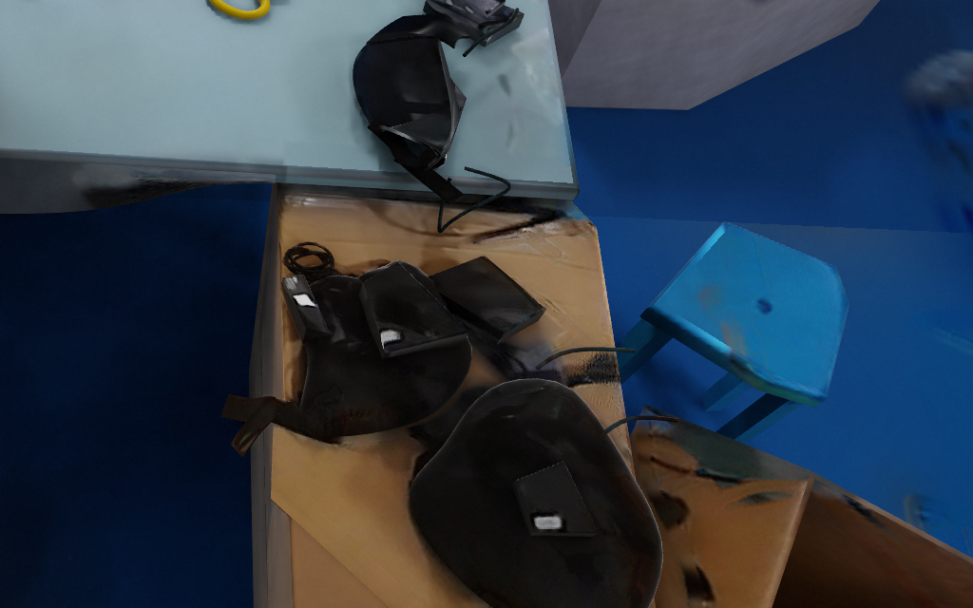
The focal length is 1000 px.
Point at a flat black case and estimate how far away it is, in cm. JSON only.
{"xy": [479, 310], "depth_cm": 112.8}
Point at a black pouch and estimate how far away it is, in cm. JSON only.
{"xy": [429, 101], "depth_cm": 123.3}
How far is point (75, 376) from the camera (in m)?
1.717
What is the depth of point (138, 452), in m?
1.688
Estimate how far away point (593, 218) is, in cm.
214.6
